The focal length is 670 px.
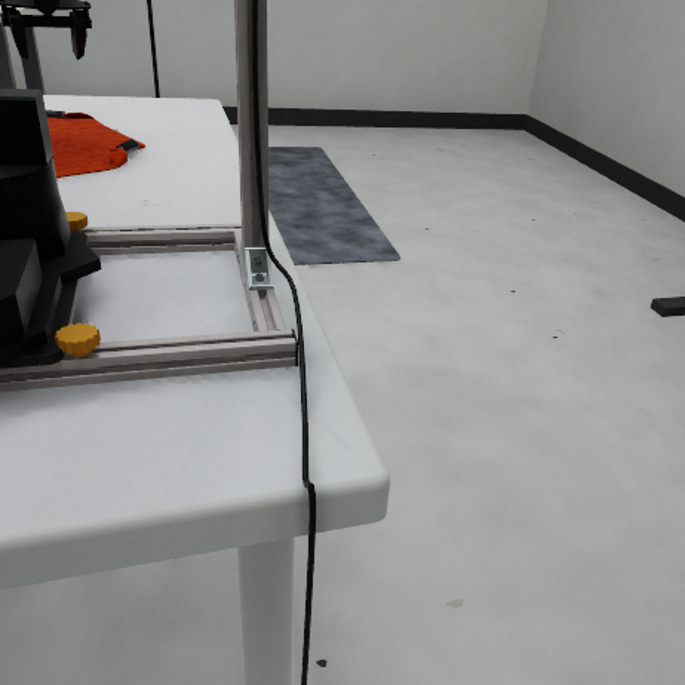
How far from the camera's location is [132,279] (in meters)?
0.581

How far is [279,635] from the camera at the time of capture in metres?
0.499

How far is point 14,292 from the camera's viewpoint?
411mm

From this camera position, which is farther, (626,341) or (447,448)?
(626,341)

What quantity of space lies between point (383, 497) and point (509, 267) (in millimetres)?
2185

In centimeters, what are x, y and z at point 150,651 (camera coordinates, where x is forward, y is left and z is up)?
(109.1, 30.1, -49.1)

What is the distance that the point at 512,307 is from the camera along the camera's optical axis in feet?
7.139

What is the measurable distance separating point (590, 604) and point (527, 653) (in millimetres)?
172

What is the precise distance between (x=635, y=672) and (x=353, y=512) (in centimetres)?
94.7

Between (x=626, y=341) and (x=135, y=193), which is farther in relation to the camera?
(x=626, y=341)

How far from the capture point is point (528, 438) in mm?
1588

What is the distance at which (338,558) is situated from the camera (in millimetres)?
1260

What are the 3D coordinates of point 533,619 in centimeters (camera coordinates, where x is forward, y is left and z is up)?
(115.3, -33.7, -48.8)

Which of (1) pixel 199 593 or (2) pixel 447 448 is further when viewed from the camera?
(2) pixel 447 448

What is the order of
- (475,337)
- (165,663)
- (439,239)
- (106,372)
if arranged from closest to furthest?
(106,372) → (165,663) → (475,337) → (439,239)

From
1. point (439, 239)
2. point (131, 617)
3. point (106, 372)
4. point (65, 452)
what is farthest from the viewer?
point (439, 239)

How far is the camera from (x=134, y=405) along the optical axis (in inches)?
16.97

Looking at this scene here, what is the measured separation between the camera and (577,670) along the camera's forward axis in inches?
42.12

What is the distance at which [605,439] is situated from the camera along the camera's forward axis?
62.77 inches

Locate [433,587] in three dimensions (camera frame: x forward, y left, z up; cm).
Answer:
(120.6, -16.8, -44.7)

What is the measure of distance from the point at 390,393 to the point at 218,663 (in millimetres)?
816

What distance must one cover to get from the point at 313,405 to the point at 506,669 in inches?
33.52

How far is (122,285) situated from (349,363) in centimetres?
128.8
